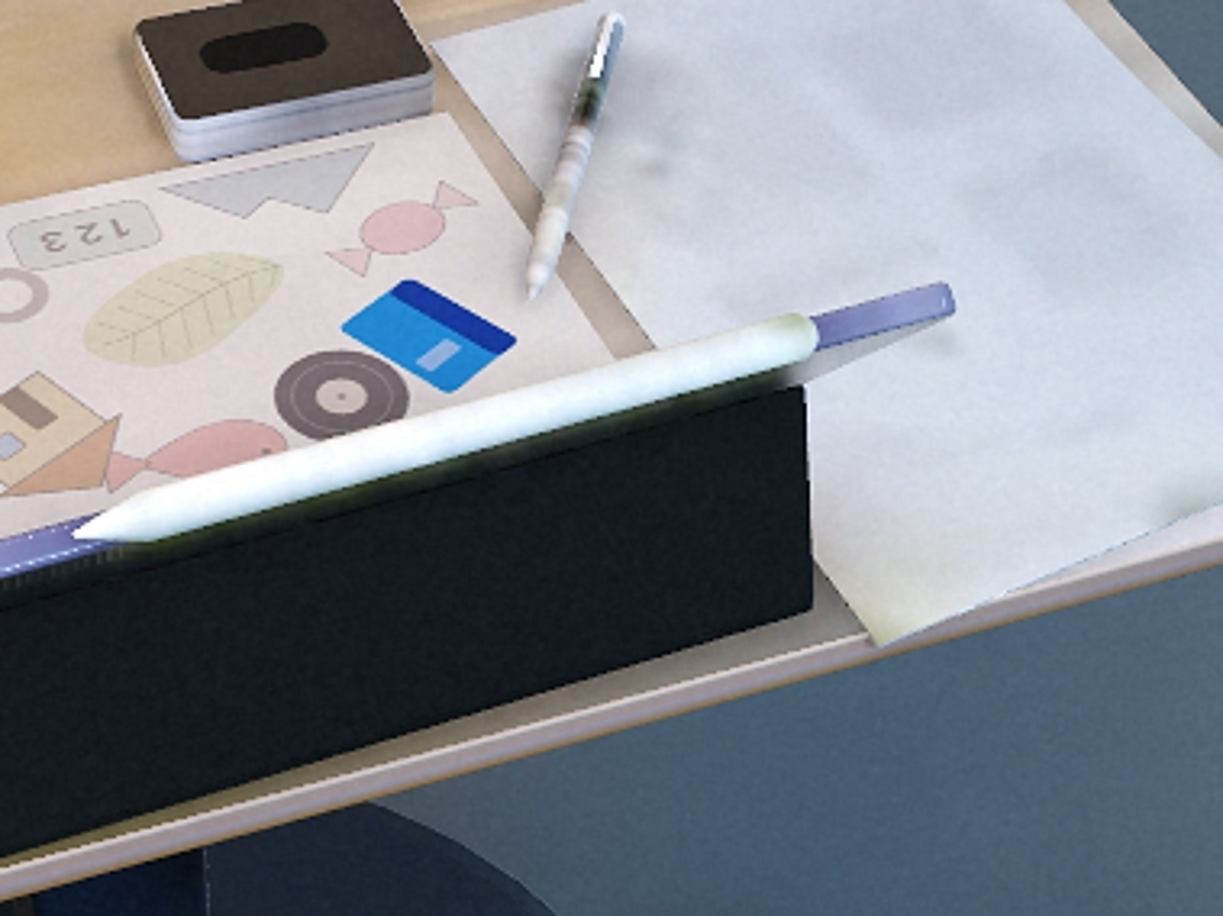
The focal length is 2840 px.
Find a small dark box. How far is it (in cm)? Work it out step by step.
Pixel: (221, 101)
Edge pixels: (148, 94), (419, 40)
Size in the image = √((419 - 148)² + (94 - 40)²) = 276 px
Physical size ≈ 9.0 cm
Distance = focal length × physical size / size in the image = 2840 × 9.0 / 276 = 92.6 cm
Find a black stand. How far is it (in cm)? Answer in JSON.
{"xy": [437, 514], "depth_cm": 70.9}
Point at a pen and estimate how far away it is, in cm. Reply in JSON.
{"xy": [569, 185], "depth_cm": 88.3}
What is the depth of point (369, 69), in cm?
91.8
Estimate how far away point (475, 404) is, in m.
0.61
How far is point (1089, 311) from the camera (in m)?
0.85
